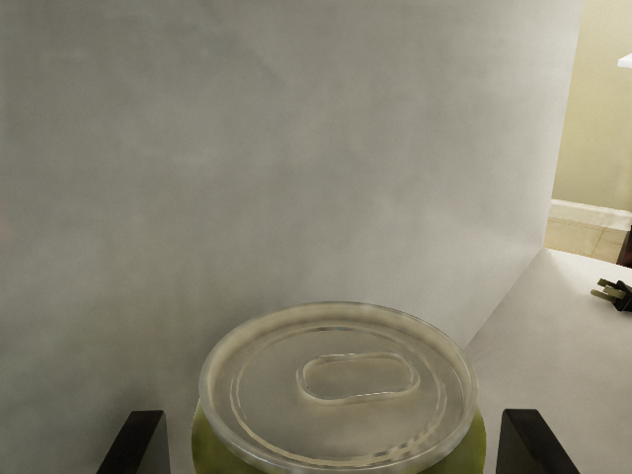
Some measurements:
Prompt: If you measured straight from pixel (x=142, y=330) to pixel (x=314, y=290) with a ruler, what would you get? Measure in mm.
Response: 72 mm

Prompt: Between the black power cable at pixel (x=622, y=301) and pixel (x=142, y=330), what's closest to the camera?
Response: pixel (x=142, y=330)

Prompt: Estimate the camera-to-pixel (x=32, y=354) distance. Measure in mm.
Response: 101 mm

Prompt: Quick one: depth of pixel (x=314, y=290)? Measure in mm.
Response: 183 mm

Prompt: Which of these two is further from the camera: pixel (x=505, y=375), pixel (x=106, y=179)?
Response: pixel (x=505, y=375)

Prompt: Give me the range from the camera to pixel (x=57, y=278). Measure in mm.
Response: 102 mm

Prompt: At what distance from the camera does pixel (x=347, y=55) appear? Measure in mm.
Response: 169 mm

